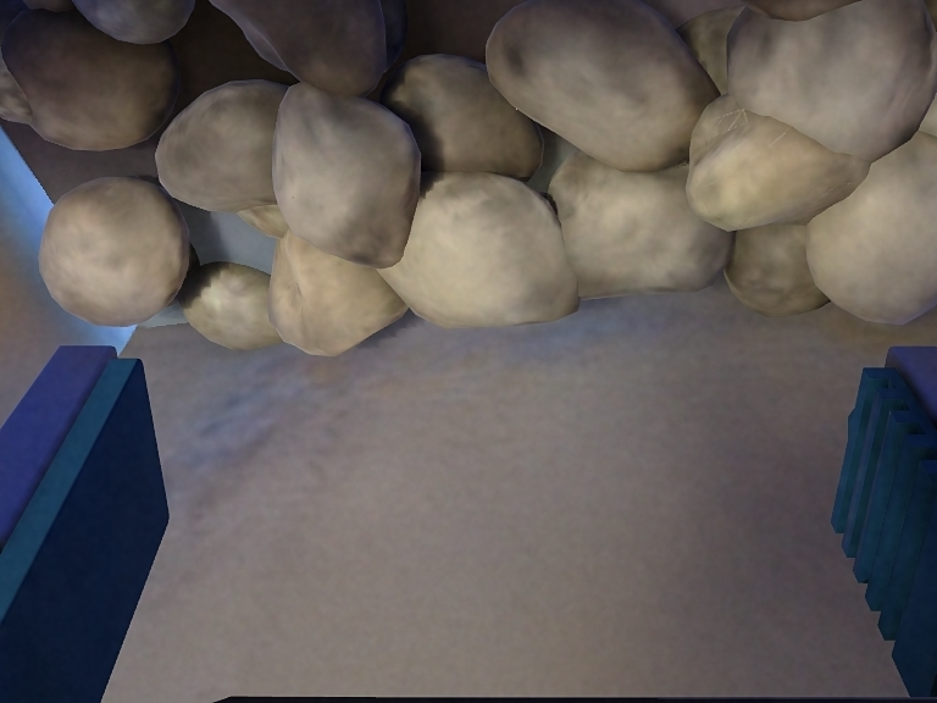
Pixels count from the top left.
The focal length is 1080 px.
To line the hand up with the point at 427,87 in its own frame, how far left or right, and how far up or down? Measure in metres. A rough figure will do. Left: 0.01 metres, then down: 0.02 metres
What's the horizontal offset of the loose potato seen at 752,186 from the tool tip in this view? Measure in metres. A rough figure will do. Right: 0.07 metres
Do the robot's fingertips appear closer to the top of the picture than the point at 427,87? No
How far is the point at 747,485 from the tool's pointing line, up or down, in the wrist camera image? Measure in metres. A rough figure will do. Down: 0.11 metres
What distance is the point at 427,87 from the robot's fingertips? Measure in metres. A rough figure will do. 0.20 metres
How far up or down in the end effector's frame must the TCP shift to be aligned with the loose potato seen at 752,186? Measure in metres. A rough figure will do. Down: 0.03 metres
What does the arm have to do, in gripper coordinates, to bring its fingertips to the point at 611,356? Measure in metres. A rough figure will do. Right: 0.04 metres, then down: 0.11 metres, then forward: 0.20 metres
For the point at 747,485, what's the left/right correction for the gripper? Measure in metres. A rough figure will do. Right: 0.07 metres
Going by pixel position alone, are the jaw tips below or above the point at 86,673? Above
